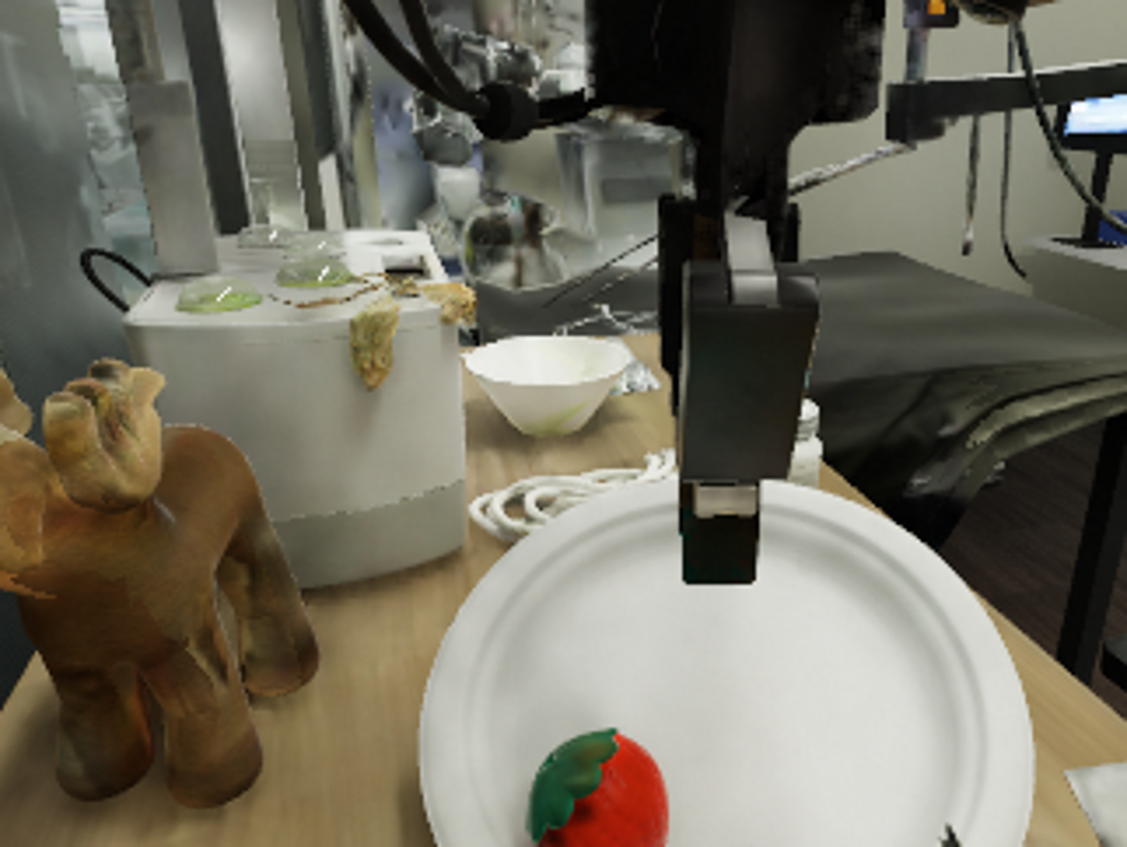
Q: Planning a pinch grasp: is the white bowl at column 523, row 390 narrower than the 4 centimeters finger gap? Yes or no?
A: No.
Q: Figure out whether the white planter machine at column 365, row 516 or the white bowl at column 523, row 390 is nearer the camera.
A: The white planter machine.
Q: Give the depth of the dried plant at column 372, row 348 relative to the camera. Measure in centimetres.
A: Around 39.9 centimeters.
